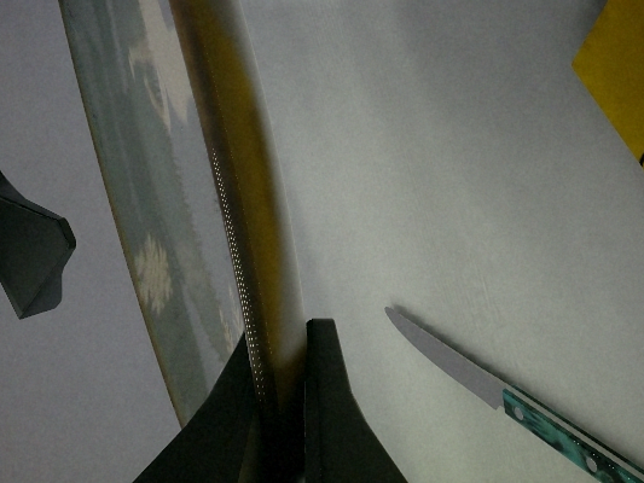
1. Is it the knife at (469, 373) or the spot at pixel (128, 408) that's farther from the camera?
The spot at pixel (128, 408)
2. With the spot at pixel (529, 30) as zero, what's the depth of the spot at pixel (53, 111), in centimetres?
43.2 cm
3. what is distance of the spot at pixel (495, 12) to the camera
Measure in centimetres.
31.6 cm
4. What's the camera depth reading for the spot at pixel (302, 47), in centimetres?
49.1 cm
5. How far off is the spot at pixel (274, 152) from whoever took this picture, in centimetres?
13.8 cm
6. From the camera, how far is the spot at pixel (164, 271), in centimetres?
30.5 cm
